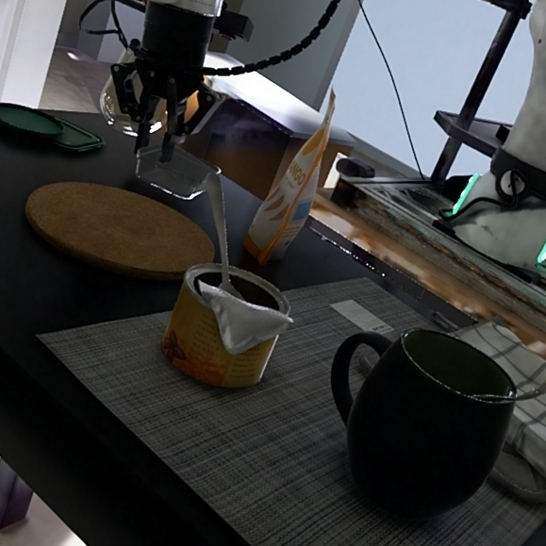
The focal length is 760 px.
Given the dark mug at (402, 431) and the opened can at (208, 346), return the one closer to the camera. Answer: dark mug
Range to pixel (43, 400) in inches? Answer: 20.2
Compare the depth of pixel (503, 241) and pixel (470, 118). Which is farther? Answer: pixel (470, 118)
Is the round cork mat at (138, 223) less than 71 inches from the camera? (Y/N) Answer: Y.
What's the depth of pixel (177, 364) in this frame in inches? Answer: 22.8
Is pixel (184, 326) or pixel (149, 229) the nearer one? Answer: pixel (184, 326)
